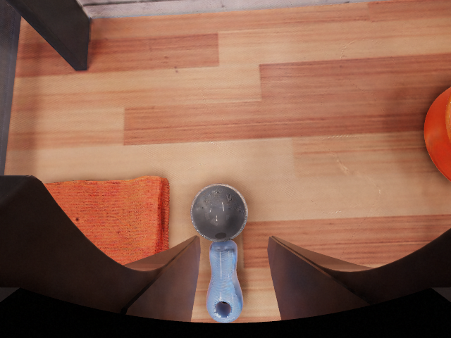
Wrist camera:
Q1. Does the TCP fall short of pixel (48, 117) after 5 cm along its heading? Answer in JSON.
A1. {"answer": true}

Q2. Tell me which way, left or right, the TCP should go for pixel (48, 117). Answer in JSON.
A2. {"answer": "left"}

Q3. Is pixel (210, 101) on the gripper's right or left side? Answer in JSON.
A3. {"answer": "left"}

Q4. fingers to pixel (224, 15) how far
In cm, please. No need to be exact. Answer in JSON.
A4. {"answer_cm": 18}

